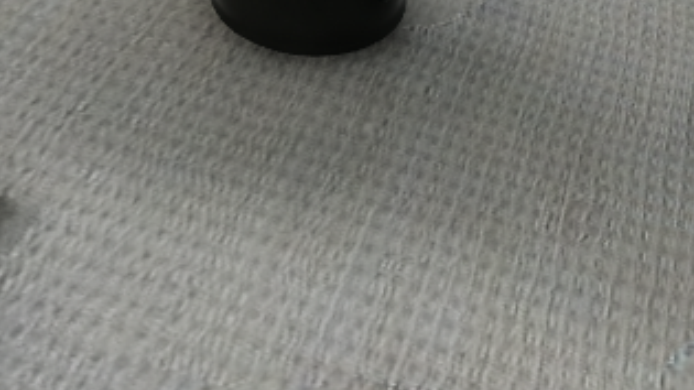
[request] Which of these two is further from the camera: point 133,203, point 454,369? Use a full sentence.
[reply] Of point 133,203 and point 454,369, the more distant from the viewpoint is point 133,203.
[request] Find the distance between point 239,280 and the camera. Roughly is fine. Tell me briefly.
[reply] Point 239,280 has a depth from the camera of 34 cm.
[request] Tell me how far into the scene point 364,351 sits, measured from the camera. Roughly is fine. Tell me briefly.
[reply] The range from the camera to point 364,351 is 32 cm.
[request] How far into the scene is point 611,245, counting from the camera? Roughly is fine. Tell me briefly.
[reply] Point 611,245 lies at roughly 35 cm from the camera.
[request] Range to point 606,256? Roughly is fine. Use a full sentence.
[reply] As far as I can tell, point 606,256 is 35 cm from the camera.
